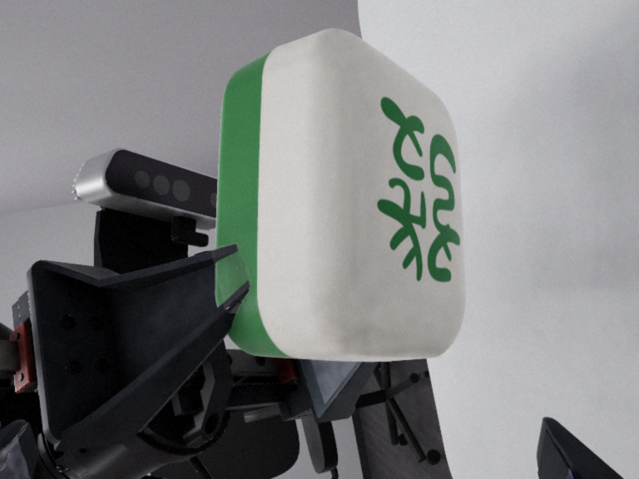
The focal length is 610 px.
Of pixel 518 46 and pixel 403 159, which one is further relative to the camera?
pixel 518 46

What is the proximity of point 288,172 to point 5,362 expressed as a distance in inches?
4.09

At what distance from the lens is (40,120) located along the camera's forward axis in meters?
1.844

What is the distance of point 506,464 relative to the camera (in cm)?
40.8

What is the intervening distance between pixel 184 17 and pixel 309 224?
4.158ft

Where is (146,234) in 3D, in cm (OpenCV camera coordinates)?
(-8.2, -0.3, 28.9)

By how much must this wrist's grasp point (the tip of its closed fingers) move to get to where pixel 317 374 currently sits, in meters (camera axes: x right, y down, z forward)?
(0.005, 0.023, 0.159)

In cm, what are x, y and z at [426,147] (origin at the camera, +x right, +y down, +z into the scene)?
(3.5, -3.0, 19.8)

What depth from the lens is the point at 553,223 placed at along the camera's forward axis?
0.307 metres

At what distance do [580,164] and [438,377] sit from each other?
0.269 m

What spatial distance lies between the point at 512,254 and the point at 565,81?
109mm

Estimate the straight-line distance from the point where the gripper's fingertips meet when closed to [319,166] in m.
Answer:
0.084

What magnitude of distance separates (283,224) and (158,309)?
57mm

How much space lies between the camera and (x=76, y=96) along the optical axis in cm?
168.6

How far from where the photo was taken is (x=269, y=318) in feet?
0.561

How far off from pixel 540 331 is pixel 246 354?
171 mm

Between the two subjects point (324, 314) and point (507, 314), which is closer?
point (324, 314)

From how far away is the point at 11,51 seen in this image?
51.76 inches

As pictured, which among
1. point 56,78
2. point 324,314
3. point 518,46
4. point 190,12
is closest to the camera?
point 324,314

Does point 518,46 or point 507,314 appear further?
point 507,314

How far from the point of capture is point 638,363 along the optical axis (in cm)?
26.5

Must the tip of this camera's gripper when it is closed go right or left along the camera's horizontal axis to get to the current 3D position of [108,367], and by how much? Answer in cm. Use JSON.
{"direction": "left", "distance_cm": 6.2}

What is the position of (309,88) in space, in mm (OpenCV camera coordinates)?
(-3, -43, 174)

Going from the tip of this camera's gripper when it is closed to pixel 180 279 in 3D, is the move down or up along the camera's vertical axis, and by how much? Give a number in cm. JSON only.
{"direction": "up", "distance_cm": 2.4}

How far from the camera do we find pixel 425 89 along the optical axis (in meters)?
0.214

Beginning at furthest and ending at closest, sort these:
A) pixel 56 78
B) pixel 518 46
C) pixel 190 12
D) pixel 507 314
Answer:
pixel 56 78, pixel 190 12, pixel 507 314, pixel 518 46

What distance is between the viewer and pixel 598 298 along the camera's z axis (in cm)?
28.3
